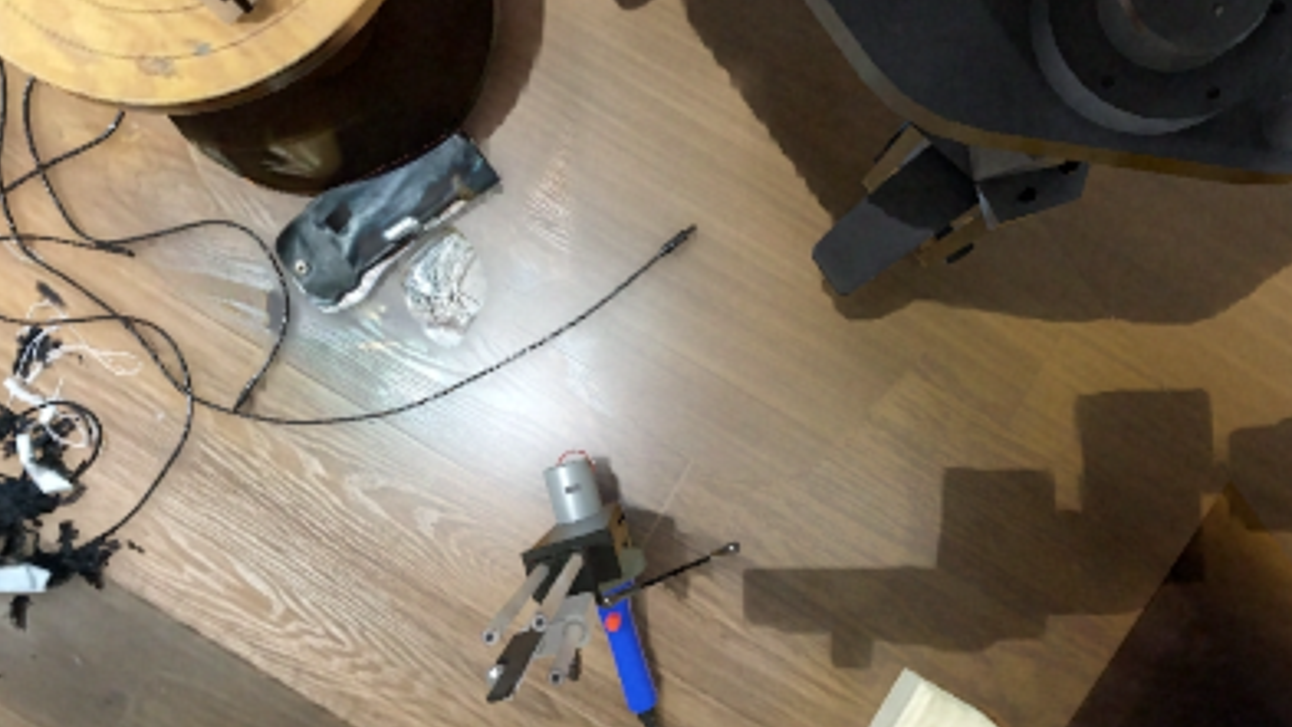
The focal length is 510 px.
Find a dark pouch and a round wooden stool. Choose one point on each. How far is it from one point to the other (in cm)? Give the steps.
Dark pouch: pixel (353, 258), depth ≈ 45.9 cm
Round wooden stool: pixel (327, 80), depth ≈ 46.6 cm
Offset across the image ≈ 16.8 cm
Depth offset = 46.6 - 45.9 = 0.7 cm
Distance = √(offset across the image² + depth offset²) = √(16.8² + 0.7²) = 16.8 cm
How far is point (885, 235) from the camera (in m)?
0.321
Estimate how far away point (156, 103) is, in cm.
32.8
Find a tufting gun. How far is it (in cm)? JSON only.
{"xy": [603, 574], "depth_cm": 33.7}
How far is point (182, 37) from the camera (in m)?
0.327
